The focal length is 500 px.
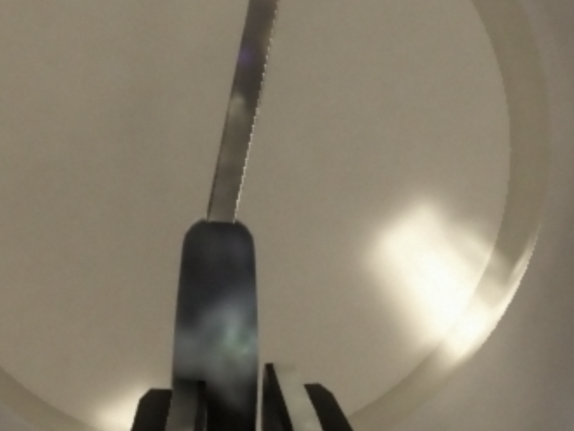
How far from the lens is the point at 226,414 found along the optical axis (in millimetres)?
100

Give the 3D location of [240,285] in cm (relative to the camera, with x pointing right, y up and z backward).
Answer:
(-0.9, -1.4, -9.7)

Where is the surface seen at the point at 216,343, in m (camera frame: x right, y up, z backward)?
(-0.013, -0.026, -0.098)

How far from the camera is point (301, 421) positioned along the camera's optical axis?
0.270 ft

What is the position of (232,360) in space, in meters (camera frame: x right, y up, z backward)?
(-0.010, -0.030, -0.098)

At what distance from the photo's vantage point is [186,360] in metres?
0.097

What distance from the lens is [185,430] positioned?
78mm

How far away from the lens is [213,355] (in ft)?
0.321

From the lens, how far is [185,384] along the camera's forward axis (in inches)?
3.74

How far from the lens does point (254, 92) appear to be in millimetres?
92

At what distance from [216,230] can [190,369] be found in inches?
1.16

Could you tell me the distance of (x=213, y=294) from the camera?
0.316 ft

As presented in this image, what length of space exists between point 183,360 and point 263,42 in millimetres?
65

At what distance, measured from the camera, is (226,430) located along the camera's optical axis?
0.328 feet

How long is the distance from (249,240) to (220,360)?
0.025 meters
